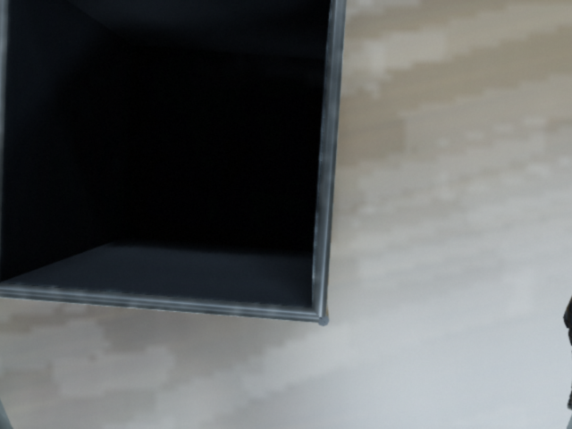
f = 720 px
**whats closer to the camera the surface at 206,21 or the surface at 250,109
Reply in plain English.**
The surface at 206,21 is nearer.

**How much distance lies between the surface at 164,195 and the surface at 525,120, point to point? Reply in plain English.**
Close to 14.9 cm.

**Can you see whether the surface at 78,37 or the surface at 51,405 is farther from the camera? Reply in plain English.**
The surface at 51,405 is deeper.

**Guess how far the surface at 296,367 is from the lens. Reply in plain English.**
It's 29.7 cm away.

**Quick check: how far is the surface at 250,109 from the surface at 296,367? Reply in plain English.**
10.8 cm

**What distance separates the surface at 78,37 from the surface at 51,405? Reply in plain English.**
Close to 16.0 cm.

**What's the depth to the surface at 525,120? Reply in plain English.**
I'd estimate 28.7 cm.

**Depth reading at the surface at 164,195? Reply in plain English.**
29.2 cm, roughly.

